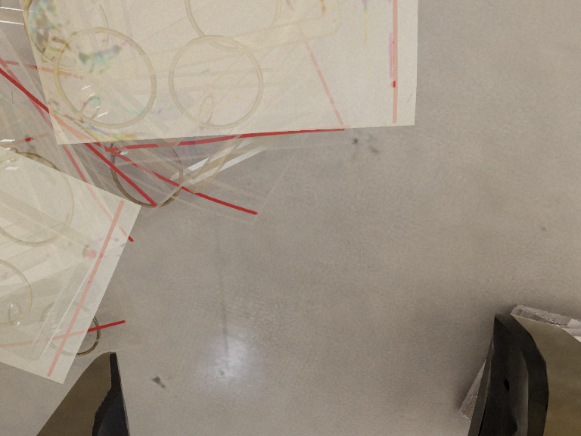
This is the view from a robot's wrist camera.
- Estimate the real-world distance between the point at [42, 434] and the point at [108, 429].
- 12 mm
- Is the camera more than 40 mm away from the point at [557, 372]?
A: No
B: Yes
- B: Yes
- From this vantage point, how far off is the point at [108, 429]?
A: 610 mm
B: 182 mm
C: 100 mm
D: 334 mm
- C: 100 mm
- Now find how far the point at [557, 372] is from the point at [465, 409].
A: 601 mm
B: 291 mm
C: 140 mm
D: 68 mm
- C: 140 mm
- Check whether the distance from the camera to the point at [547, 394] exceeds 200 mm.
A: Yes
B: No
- B: No
